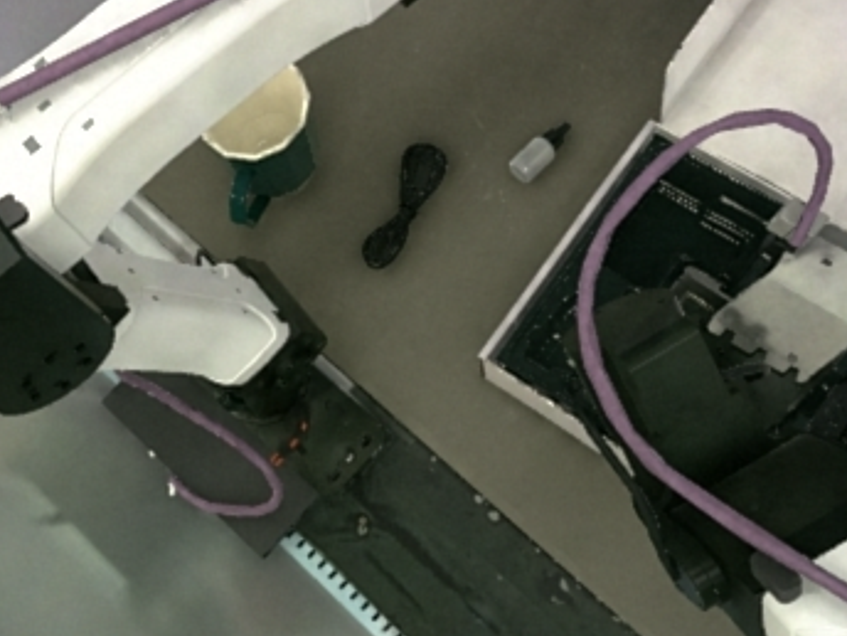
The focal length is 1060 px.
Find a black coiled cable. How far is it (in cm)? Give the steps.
Location: (432, 154)
Edges: (377, 270), (432, 145)
Size in pixels = sqrt((432 - 377)^2 + (270 - 145)^2) = 137 px
True size: about 11.4 cm
Depth = focal length * true size / size in pixels = 1060 * 11.4 / 137 = 88.2 cm
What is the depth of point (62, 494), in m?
0.847
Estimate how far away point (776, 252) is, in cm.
55.1
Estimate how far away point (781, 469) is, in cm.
44.8
